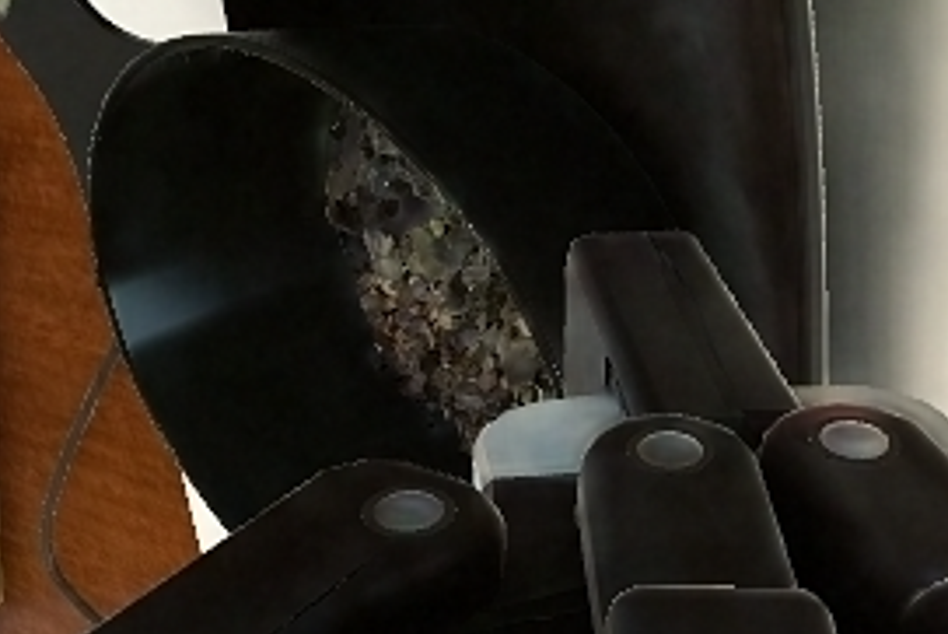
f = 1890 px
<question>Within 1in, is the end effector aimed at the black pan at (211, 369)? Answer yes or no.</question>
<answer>No</answer>
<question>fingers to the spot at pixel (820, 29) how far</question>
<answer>3.1in</answer>
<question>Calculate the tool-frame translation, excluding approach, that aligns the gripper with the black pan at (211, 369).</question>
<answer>Left by 1.5in / down by 2.1in</answer>
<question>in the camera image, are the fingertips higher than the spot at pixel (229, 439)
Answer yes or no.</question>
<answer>Yes</answer>
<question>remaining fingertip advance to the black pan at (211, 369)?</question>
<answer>3.8in</answer>
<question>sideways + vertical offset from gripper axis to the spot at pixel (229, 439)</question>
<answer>Left by 1.4in / down by 2.4in</answer>
